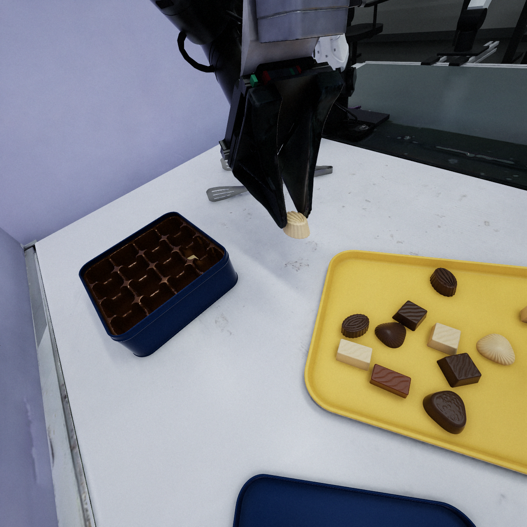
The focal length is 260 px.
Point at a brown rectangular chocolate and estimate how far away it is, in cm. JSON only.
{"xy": [391, 376], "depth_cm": 26.0}
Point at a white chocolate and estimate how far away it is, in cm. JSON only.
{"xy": [297, 229], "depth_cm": 26.1}
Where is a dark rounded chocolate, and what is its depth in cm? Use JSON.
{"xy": [396, 337], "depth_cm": 29.0}
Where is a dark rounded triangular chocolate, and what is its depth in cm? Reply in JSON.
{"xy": [452, 418], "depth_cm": 22.8}
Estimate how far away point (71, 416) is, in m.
0.336
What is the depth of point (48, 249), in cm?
57.6
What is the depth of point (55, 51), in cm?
51.7
